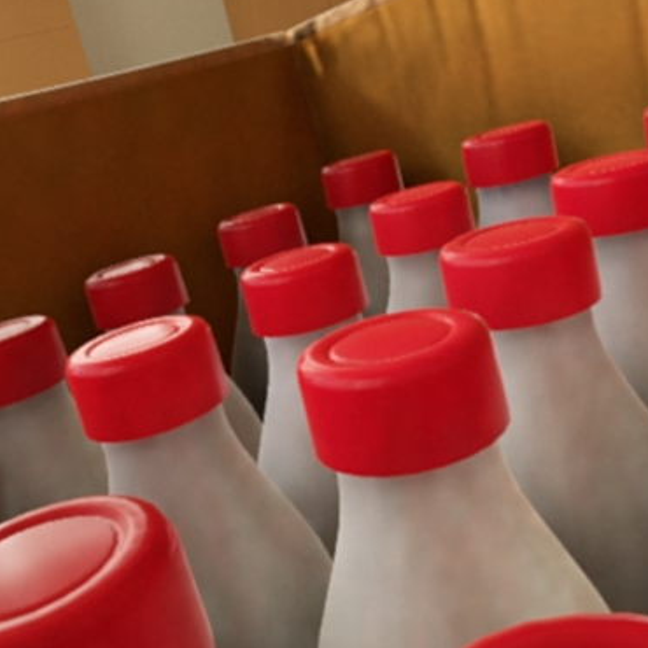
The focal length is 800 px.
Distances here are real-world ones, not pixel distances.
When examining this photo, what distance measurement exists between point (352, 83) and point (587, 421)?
0.692 ft

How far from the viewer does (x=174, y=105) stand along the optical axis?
287mm

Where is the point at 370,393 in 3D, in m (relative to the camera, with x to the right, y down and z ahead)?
(0.006, 0.009, 0.105)

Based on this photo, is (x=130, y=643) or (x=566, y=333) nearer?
(x=130, y=643)

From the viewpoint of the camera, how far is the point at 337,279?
7.21 inches

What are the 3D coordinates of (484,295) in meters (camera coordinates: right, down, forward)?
(0.030, -0.005, 0.152)

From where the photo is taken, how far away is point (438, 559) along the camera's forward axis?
11.2 cm

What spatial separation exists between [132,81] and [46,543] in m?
0.224

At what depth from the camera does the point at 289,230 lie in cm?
26.8

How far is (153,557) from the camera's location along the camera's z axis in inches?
2.88

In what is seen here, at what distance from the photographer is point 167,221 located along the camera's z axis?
283 mm

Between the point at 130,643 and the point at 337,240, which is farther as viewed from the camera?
the point at 337,240

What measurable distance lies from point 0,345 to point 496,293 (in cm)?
11.1

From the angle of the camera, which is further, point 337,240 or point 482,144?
point 337,240

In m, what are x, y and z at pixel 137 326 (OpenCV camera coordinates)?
(-0.038, 0.000, 0.160)

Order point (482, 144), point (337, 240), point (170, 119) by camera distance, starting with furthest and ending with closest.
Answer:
point (337, 240), point (170, 119), point (482, 144)

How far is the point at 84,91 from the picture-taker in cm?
25.8

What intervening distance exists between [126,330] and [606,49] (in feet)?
0.647

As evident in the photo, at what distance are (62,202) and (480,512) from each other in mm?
186

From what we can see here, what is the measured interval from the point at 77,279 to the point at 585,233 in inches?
6.46

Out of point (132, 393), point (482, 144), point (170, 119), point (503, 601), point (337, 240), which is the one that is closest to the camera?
point (503, 601)

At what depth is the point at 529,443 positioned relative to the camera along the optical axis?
0.511ft

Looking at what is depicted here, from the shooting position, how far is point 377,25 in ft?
1.021
